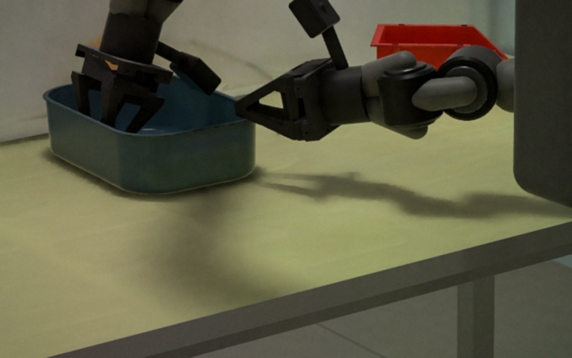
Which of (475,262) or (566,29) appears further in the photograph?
(475,262)

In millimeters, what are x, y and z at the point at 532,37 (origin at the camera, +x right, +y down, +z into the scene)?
(207, -119, 1719)

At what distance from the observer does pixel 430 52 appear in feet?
7.738

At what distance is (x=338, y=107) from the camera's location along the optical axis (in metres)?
2.016

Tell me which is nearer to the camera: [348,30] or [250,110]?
[250,110]

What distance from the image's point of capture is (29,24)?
86.99 inches

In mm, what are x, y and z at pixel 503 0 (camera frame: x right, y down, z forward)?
(277, -227, 2601)

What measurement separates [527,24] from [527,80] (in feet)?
0.158

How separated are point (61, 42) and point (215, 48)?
20.6 cm

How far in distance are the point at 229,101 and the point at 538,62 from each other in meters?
0.520

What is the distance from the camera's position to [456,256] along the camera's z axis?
1875 millimetres

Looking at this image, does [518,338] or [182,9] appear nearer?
[182,9]

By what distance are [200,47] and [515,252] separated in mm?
575

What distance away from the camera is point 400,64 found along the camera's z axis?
196.3cm

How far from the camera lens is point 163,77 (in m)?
2.084

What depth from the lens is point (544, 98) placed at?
67.69 inches

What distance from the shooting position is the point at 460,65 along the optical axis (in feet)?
6.413

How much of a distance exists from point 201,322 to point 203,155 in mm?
363

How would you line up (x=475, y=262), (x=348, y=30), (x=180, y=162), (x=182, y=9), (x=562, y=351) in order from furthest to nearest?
(x=562, y=351) → (x=348, y=30) → (x=182, y=9) → (x=180, y=162) → (x=475, y=262)

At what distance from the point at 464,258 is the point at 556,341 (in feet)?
5.913

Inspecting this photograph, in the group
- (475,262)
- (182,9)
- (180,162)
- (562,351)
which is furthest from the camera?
(562,351)

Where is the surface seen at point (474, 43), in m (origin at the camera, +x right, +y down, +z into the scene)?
(0.226, -0.162, 2.444)

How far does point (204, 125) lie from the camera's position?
2207 mm
